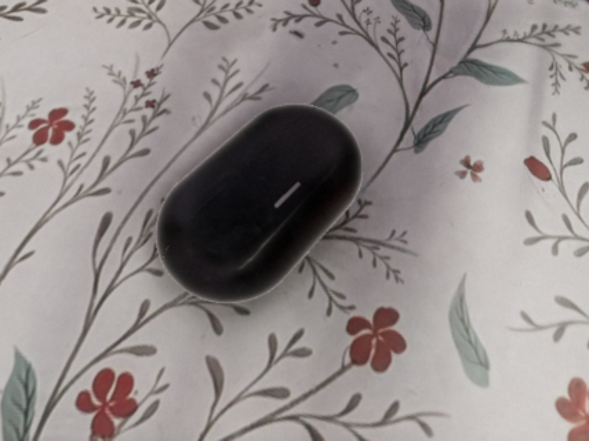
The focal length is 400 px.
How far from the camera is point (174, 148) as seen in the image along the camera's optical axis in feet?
0.440

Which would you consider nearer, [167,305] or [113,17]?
[167,305]

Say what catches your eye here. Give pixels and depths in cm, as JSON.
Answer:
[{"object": "black charging case", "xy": [294, 186], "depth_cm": 10.5}]

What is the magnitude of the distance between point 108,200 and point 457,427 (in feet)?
0.398

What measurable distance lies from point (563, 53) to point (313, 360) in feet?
0.535

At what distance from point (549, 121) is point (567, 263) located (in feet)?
0.187

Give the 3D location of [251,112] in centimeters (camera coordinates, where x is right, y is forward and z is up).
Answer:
(-1.5, 14.2, 3.8)

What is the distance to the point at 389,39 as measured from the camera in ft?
0.529

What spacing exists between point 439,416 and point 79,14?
0.602 feet

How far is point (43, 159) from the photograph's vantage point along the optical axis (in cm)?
12.9

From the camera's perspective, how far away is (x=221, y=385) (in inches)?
4.26

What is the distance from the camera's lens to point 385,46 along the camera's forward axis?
0.160m

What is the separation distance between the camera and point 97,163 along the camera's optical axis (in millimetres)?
130

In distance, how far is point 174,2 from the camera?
159 millimetres

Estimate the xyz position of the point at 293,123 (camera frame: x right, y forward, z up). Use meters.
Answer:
(0.000, 0.113, 0.027)

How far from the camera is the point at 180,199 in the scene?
103mm

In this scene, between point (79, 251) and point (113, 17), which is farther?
point (113, 17)

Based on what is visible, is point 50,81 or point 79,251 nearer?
point 79,251
